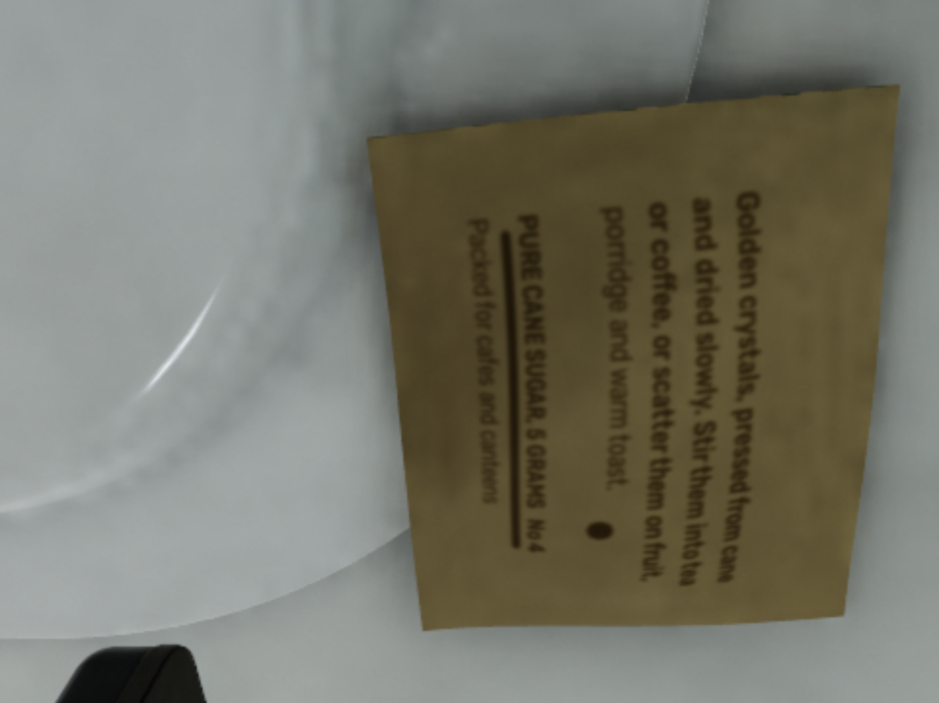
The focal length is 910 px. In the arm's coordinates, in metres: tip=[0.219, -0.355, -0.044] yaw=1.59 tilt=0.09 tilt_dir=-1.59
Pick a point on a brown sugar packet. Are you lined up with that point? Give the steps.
Brown sugar packet: pixel (602, 341)
Where the gripper would land: (625, 547)
Error right in the picture ≈ -0.003 m
Error up in the picture ≈ 0.025 m
Picture right, in the arm's axes = (cos(yaw), sin(yaw)) = (cos(1.59), sin(1.59)) = (-0.019, 1.000)
Picture up, in the arm's axes = (-sin(yaw), cos(yaw)) = (-1.000, -0.019)
Move = error right · picture right + error up · picture up = -0.003 · (-0.019, 1.000) + 0.025 · (-1.000, -0.019) = (-0.025, -0.003) m
Target = tip + move = (0.219, -0.355) + (-0.025, -0.003) = (0.194, -0.358) m
Length of the move = √((-0.025)² + (-0.003)²) = 0.025 m
Lined up (within 0.02 m)? 0.025 ≥ 0.02, so no
